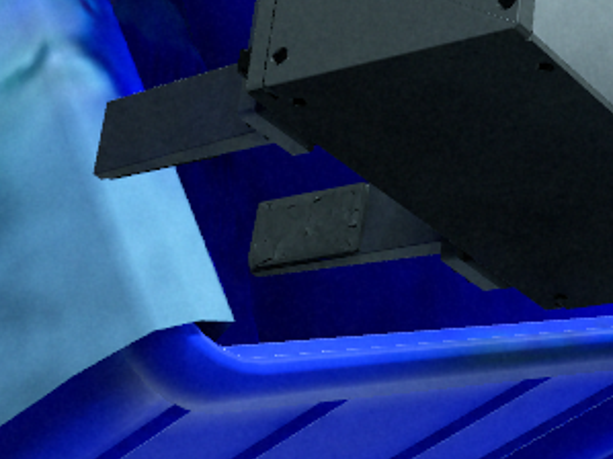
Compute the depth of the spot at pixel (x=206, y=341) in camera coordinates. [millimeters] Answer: 814 millimeters
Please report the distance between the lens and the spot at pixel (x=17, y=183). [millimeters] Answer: 841 millimeters
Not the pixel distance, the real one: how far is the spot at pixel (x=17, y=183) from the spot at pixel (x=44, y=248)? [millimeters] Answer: 33 millimeters
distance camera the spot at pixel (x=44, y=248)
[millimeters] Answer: 829 millimeters
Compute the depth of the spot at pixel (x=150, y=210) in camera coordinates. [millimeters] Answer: 825 millimeters
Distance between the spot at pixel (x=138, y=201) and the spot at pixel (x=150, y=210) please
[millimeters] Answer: 6 millimeters
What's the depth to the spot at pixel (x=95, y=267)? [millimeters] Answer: 816 millimeters
